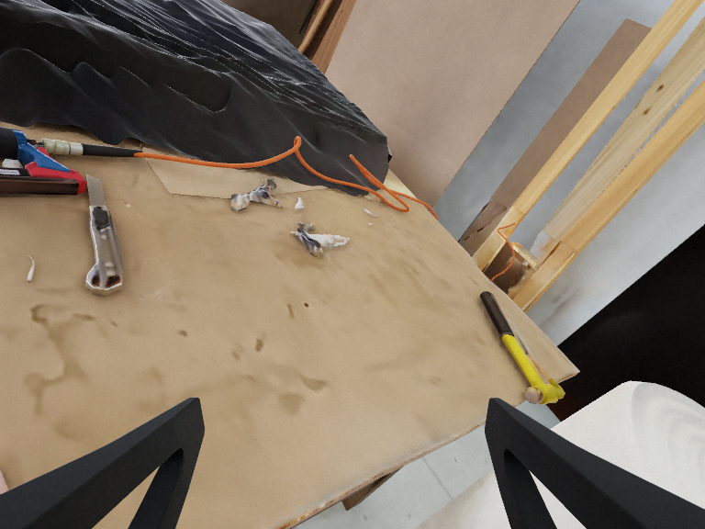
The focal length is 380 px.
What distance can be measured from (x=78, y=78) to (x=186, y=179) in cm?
23.5

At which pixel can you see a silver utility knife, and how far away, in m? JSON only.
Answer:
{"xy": [105, 245], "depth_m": 0.438}

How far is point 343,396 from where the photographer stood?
0.45m

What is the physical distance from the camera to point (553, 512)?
0.35 meters

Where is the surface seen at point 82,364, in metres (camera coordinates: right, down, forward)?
(-0.241, 0.089, 0.340)

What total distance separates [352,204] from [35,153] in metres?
0.56

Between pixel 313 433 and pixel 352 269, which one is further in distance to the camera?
pixel 352 269

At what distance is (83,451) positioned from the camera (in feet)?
0.96

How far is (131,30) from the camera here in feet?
2.62

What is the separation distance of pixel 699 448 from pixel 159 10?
1.43m

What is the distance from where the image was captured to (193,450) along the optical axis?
0.11 m

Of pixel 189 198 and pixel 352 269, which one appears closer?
pixel 189 198

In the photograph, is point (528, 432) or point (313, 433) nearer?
point (528, 432)

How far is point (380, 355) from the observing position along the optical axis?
53.7 cm

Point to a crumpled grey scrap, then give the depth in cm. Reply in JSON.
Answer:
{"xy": [259, 196], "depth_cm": 67.8}

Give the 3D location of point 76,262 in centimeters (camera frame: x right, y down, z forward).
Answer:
(-30.0, -0.2, 41.5)

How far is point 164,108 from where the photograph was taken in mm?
697

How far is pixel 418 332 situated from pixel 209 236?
0.35 metres

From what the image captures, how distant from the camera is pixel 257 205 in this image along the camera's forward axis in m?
0.68
